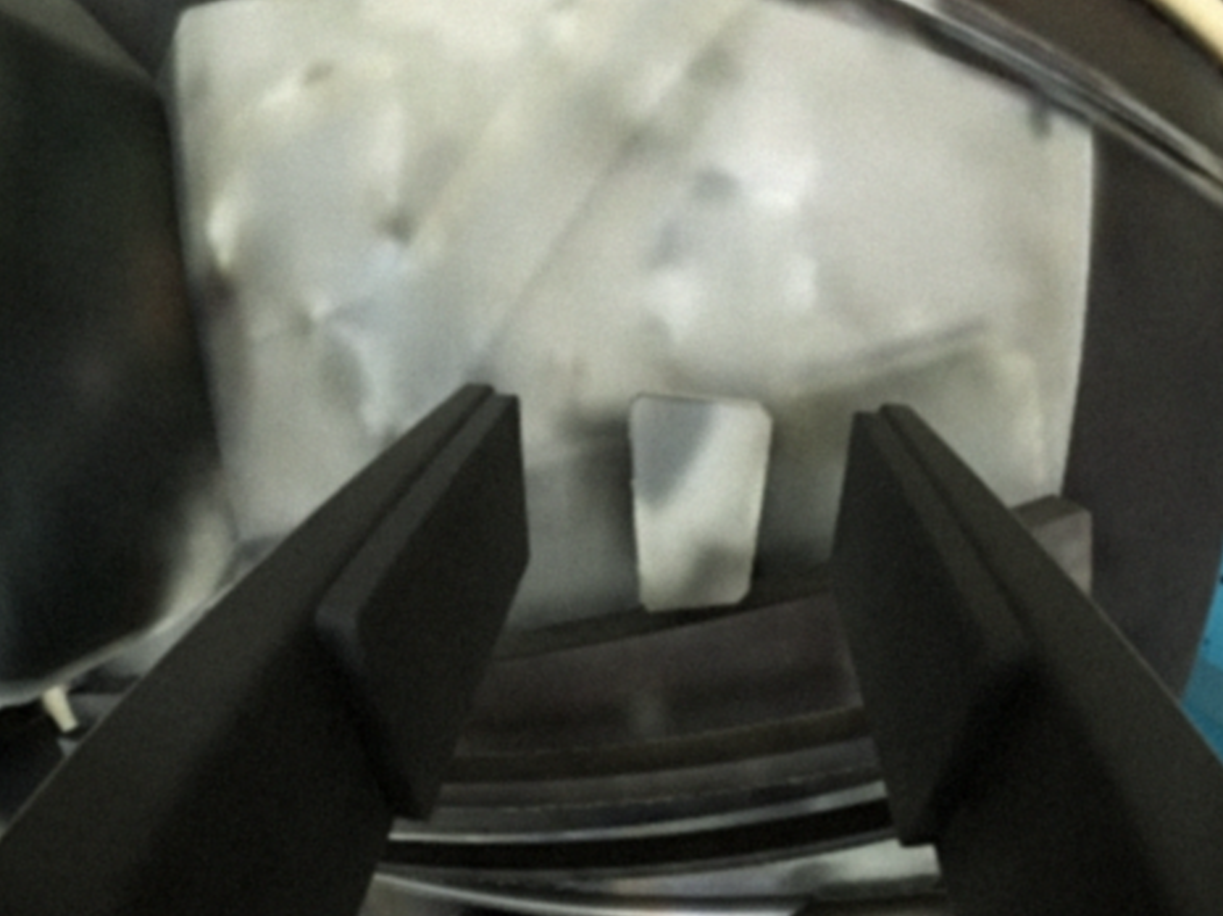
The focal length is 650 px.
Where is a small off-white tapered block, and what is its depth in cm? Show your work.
Location: (693, 446)
Edges: (700, 394), (700, 604)
Size in pixels = 604 - 394 = 210 px
Physical size ~ 3.3 cm
Depth = focal length * physical size / size in pixels = 650 * 3.3 / 210 = 10.2 cm
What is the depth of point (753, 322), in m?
0.108
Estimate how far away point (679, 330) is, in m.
0.108
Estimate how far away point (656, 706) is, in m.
0.100
